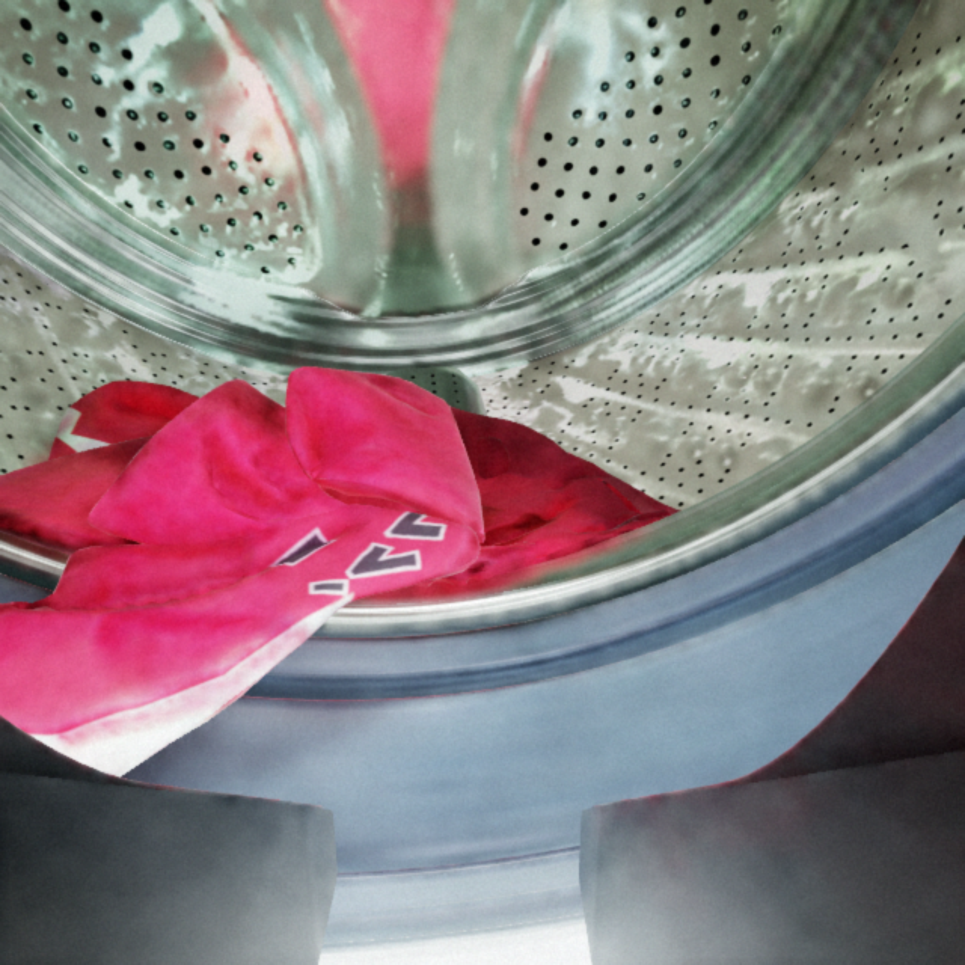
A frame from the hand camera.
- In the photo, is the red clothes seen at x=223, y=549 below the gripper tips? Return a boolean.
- False
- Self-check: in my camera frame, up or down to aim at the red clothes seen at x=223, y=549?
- Up
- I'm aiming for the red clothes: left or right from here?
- Left
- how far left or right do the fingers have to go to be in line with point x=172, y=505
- Left: 2.5 in
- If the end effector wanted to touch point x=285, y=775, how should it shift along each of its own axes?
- Left: 1.7 in; down: 1.8 in; forward: 2.7 in
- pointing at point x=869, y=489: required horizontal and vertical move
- Right: 4.1 in; up: 0.6 in
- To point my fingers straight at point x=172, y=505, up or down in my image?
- Up
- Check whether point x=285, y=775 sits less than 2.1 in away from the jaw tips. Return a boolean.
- False
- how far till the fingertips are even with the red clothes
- About 2.8 in
